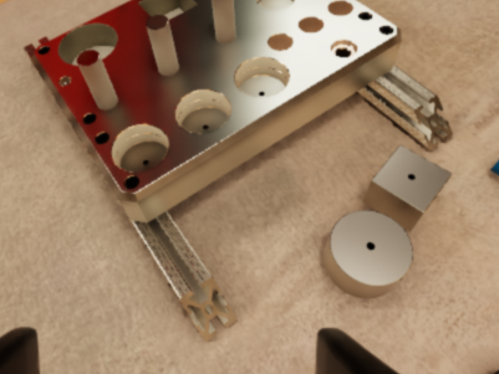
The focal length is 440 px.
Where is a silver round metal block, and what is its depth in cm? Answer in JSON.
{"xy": [386, 259], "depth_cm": 27.4}
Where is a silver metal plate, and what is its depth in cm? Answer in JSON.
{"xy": [227, 100], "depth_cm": 31.9}
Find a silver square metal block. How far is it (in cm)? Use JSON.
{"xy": [405, 200], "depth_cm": 29.1}
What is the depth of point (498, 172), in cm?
31.9
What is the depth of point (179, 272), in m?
0.29
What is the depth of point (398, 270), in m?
0.27
